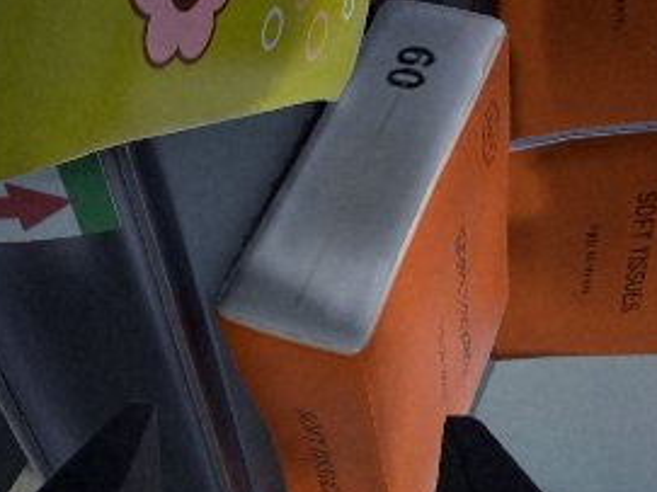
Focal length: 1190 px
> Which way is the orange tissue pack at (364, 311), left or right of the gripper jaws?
Measured against the claw, the orange tissue pack at (364, 311) lies right.
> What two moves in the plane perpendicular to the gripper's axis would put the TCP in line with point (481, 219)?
To line the gripper up with point (481, 219) in its own frame, it should move 40 millimeters right and 62 millimeters down.
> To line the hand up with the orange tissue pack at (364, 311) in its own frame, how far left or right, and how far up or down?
Aligning the claw with the orange tissue pack at (364, 311) in the gripper's own frame takes 12 millimeters right and 48 millimeters down.
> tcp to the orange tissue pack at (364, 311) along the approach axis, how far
The gripper's remaining advance to be level with the orange tissue pack at (364, 311) is 92 millimeters.
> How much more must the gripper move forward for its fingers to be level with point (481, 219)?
Only counting the approach direction, point (481, 219) is forward of the fingertip plane by 149 millimeters.
